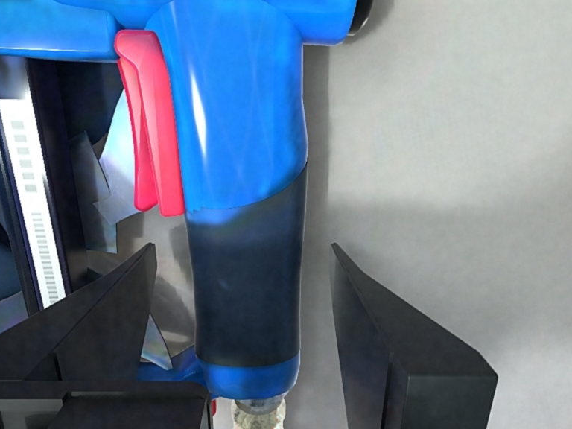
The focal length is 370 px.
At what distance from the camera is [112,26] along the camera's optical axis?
10.8 cm

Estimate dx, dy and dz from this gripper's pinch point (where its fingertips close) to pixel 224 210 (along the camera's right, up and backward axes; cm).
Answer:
(-0.3, 1.9, 3.0)

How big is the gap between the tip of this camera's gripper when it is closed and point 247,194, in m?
0.040

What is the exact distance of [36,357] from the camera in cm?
8.4

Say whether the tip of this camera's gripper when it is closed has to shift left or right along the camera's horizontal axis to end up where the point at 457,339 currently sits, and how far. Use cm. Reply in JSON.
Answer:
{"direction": "right", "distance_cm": 6.2}

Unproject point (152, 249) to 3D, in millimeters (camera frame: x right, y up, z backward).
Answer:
(-56, -14, -149)

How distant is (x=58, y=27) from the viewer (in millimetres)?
106

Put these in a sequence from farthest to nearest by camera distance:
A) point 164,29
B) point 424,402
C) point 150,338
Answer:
point 150,338 → point 164,29 → point 424,402

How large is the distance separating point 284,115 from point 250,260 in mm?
53

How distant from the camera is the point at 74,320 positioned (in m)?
0.098

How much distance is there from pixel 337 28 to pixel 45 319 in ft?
0.396

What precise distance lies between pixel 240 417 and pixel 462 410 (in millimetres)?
113

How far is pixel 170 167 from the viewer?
12.3 cm

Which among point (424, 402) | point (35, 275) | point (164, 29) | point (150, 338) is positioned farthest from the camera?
point (150, 338)

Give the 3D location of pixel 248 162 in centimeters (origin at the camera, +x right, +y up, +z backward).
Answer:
(-1.3, 1.7, -12.1)

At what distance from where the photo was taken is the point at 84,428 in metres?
0.068

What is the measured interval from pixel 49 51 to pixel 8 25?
0.041 feet

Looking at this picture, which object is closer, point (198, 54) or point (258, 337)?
point (198, 54)

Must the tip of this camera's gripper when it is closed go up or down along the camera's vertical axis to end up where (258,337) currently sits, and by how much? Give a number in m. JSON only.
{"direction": "down", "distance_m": 0.031}

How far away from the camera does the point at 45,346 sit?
87mm

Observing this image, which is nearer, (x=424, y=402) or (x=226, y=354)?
(x=424, y=402)

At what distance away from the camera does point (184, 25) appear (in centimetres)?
10.6

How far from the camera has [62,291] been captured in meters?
0.137

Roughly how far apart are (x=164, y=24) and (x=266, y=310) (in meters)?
0.104

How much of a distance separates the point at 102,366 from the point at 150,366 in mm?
67

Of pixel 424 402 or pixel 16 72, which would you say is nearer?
pixel 424 402

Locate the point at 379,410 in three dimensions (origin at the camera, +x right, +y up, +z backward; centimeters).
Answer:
(2.4, -5.2, -9.8)
